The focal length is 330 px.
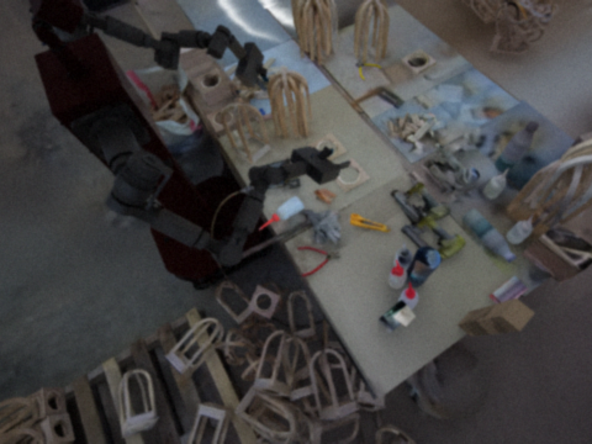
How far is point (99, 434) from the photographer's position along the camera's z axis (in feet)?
5.157

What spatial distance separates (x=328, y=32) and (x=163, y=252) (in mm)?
1315

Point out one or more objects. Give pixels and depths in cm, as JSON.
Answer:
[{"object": "white glue bottle", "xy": [290, 204], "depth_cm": 124.4}]

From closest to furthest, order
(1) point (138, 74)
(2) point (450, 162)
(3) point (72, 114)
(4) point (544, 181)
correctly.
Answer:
1. (3) point (72, 114)
2. (4) point (544, 181)
3. (2) point (450, 162)
4. (1) point (138, 74)

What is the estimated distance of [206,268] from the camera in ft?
5.412

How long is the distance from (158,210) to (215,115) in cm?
81.6

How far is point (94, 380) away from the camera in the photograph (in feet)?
5.701

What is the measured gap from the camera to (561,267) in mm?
1007

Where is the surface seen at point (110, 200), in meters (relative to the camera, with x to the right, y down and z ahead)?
(-0.446, -0.052, 0.844)

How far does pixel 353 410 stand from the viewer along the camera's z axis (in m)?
1.350

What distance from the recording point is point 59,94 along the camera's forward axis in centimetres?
89.3

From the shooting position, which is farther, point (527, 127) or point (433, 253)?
point (527, 127)

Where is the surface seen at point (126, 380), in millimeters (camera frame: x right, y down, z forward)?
(-764, 719, 1579)

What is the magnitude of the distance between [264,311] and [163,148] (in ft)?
2.914

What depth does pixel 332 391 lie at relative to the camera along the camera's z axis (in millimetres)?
1333

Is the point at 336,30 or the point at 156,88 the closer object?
the point at 336,30

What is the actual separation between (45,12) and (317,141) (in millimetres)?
929

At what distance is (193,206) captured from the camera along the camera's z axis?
148.9 centimetres
